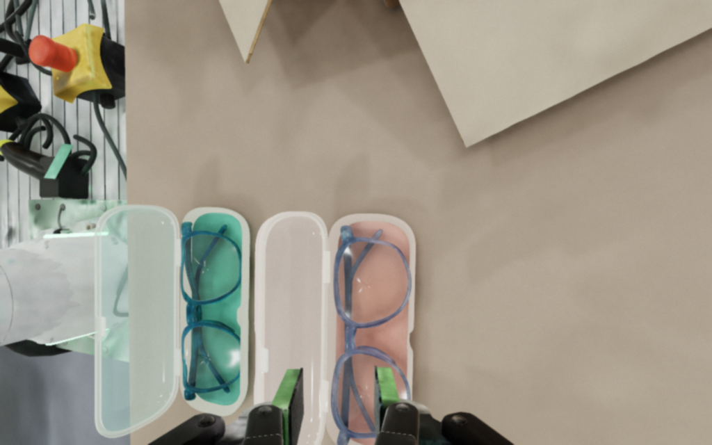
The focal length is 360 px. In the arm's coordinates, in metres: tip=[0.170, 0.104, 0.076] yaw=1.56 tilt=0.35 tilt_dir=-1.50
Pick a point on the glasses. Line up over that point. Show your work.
Glasses: at (379, 267)
Where the gripper would land: (384, 335)
Error right in the picture ≈ 0.000 m
Error up in the picture ≈ 0.049 m
Picture right, in the arm's axes = (cos(yaw), sin(yaw)) = (cos(1.56), sin(1.56)) = (0.011, 1.000)
Picture up, in the arm's axes = (-sin(yaw), cos(yaw)) = (-1.000, 0.011)
Move = error right · picture right + error up · picture up = 0.000 · (0.011, 1.000) + 0.049 · (-1.000, 0.011) = (-0.049, 0.001) m
Goal = tip + move = (0.170, 0.104) + (-0.049, 0.001) = (0.121, 0.105) m
Distance to move = √((-0.049)² + 0.001²) = 0.049 m
Already lined up (within 0.02 m)? 0.049 ≥ 0.02, so no
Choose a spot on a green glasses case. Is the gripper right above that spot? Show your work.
Green glasses case: at (129, 398)
Where the gripper would land: (384, 335)
Error right in the picture ≈ -0.191 m
Error up in the picture ≈ -0.058 m
Picture right, in the arm's axes = (cos(yaw), sin(yaw)) = (cos(1.56), sin(1.56)) = (0.011, 1.000)
Picture up, in the arm's axes = (-sin(yaw), cos(yaw)) = (-1.000, 0.011)
Move = error right · picture right + error up · picture up = -0.191 · (0.011, 1.000) + (-0.058) · (-1.000, 0.011) = (0.056, -0.192) m
Goal = tip + move = (0.170, 0.104) + (0.056, -0.192) = (0.226, -0.088) m
Distance to move = √(0.056² + (-0.192)²) = 0.200 m
Lined up (within 0.02 m)? 0.200 ≥ 0.02, so no
